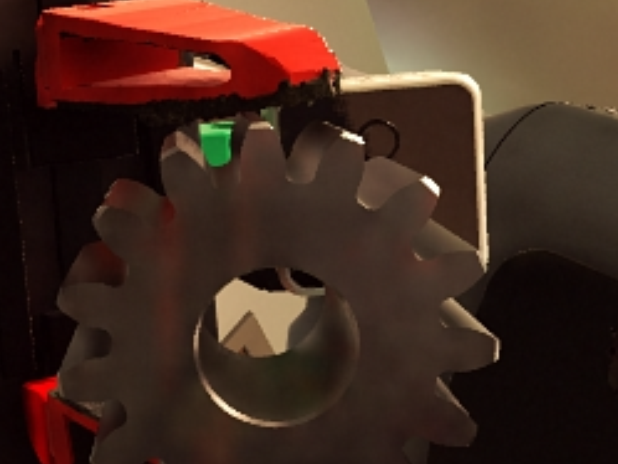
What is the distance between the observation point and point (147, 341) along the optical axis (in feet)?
0.352

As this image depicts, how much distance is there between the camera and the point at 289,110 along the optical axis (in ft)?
0.720

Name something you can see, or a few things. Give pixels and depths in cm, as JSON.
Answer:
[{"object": "steel planetary gear", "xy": [373, 403], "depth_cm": 11.0}]

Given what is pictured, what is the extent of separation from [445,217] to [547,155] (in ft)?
0.747

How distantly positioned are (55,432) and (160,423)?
0.243 feet

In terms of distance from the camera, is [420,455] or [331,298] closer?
[331,298]

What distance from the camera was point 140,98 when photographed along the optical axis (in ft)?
0.490

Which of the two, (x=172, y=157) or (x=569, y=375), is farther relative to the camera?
(x=569, y=375)

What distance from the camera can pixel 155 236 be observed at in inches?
4.17

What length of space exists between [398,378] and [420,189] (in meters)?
0.018

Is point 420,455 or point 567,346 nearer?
point 567,346

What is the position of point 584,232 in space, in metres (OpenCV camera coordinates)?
(0.099, 0.000, 0.426)

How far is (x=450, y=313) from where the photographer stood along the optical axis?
0.381 ft

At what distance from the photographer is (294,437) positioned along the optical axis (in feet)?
0.361

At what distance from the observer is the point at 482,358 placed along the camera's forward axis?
0.111m

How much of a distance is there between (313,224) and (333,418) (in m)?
0.019

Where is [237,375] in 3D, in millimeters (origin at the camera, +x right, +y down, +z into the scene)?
(-8, 15, 123)

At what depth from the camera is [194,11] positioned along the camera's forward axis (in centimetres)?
15.7
